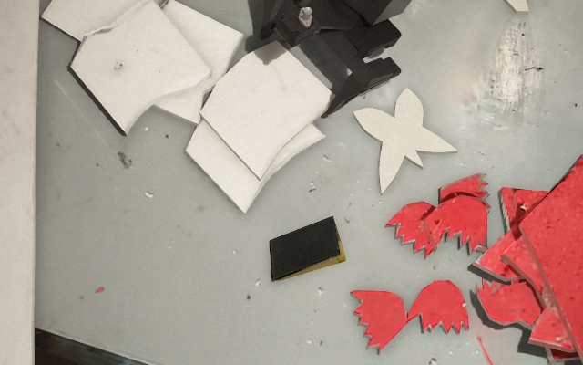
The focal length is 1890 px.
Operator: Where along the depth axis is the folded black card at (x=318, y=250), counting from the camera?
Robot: 183 cm
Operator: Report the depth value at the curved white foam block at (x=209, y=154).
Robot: 185 cm
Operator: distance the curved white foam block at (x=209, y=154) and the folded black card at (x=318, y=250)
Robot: 14 cm
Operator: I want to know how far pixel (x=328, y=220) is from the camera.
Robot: 184 cm
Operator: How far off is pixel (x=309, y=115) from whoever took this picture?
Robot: 185 cm
